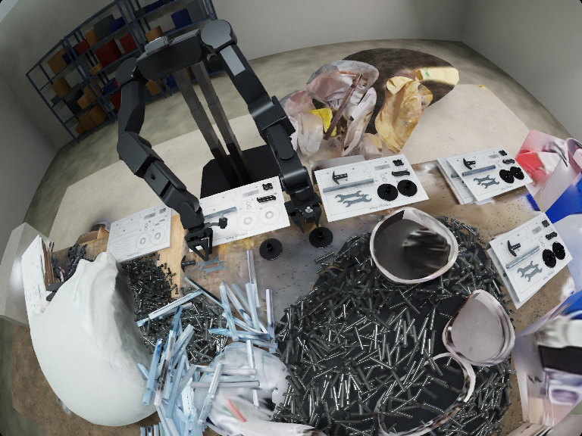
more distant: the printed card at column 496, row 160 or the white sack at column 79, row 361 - the printed card
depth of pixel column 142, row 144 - 685 millimetres
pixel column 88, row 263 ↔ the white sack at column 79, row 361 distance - 300 millimetres
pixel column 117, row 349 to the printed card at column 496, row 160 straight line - 1449 millimetres
